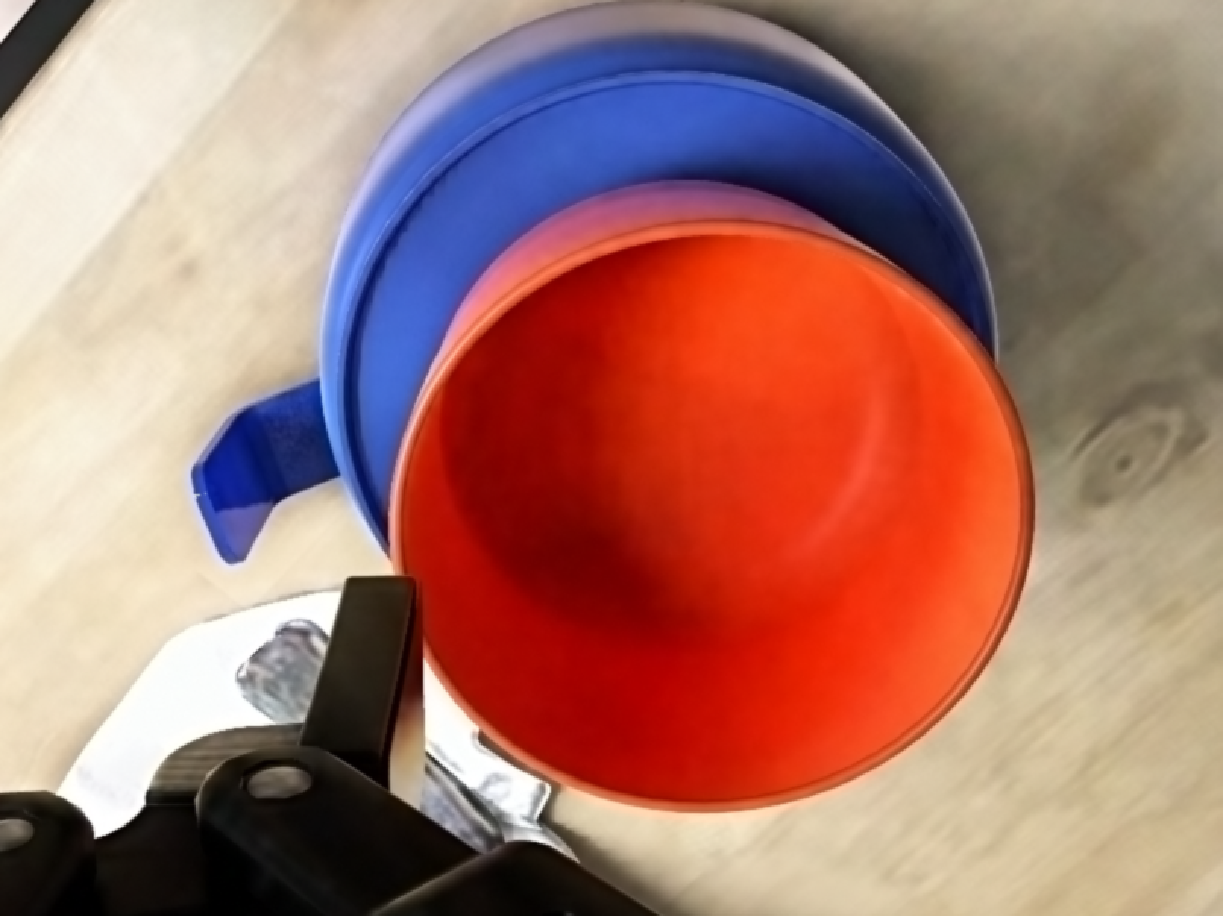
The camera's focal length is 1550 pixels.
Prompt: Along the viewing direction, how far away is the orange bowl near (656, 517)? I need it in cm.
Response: 22.5

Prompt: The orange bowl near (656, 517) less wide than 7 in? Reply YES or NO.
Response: YES

